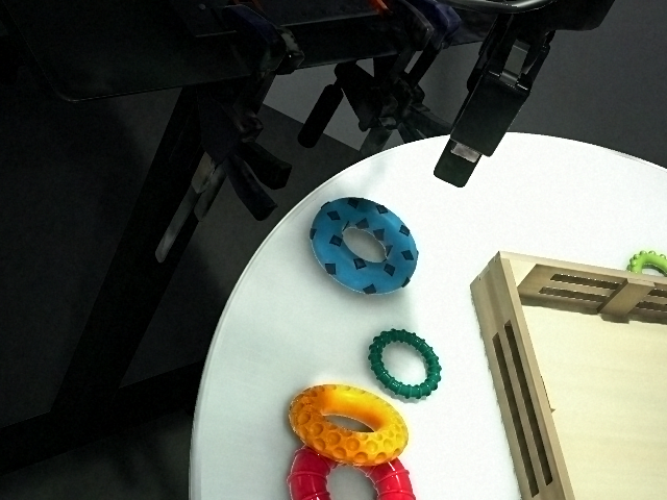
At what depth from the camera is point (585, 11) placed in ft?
1.937

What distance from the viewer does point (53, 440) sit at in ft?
5.840

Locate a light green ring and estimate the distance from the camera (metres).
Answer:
(643, 256), 1.067 metres

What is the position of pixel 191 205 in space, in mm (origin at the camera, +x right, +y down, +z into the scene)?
(-148, -46, 1129)

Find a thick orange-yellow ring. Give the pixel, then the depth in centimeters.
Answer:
(353, 444), 74.8 centimeters

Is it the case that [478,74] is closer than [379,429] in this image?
Yes

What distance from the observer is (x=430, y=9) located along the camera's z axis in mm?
1122

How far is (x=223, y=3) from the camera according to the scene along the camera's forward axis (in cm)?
104.5

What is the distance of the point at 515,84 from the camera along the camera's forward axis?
58.9 cm

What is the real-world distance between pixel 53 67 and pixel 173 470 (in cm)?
115.1

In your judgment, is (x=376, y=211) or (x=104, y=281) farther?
(x=104, y=281)

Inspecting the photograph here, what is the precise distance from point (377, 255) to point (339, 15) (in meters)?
0.300

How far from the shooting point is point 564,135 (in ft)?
8.216

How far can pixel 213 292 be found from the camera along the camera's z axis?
2217 mm

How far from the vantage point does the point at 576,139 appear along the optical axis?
2.502 m

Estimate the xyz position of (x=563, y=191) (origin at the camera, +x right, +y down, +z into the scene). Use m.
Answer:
(0.234, -0.060, 1.101)

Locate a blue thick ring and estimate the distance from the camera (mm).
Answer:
(400, 269), 903 mm

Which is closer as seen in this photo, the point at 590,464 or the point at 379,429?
the point at 379,429

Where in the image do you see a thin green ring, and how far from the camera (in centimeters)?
(423, 386), 85.7 centimeters

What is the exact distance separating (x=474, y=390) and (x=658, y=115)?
5.538 ft

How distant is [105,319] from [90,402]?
23.4cm
